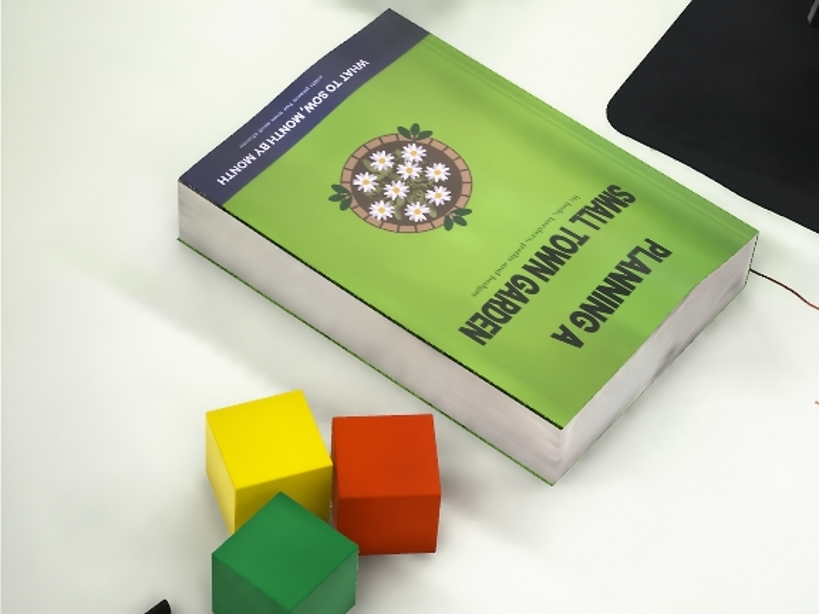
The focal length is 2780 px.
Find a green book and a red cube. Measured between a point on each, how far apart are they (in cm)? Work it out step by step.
Green book: pixel (539, 323), depth ≈ 141.7 cm
Red cube: pixel (407, 501), depth ≈ 134.2 cm
Gap in the image plane ≈ 10.6 cm
Depth gap = 141.7 - 134.2 = 7.5 cm
Distance = √(gap in the image plane² + depth gap²) = √(10.6² + 7.5²) = 13.0 cm
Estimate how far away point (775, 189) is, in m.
1.555
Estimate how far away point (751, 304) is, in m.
1.501
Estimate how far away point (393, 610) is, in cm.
135.4
